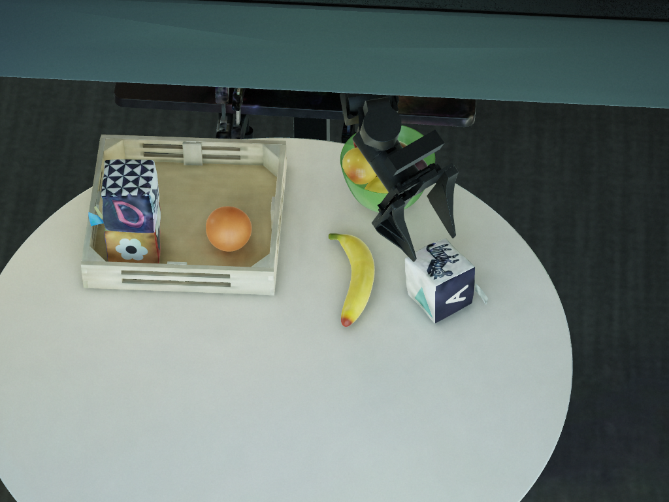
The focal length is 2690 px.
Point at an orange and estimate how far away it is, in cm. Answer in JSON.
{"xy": [235, 232], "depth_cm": 419.6}
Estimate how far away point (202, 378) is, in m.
4.081
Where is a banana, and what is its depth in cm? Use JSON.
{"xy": [358, 298], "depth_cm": 414.2}
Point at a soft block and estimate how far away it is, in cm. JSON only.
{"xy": [453, 282], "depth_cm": 410.6}
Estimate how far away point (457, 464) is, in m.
3.970
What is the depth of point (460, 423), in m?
4.020
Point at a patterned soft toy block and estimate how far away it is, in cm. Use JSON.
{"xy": [119, 193], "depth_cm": 410.4}
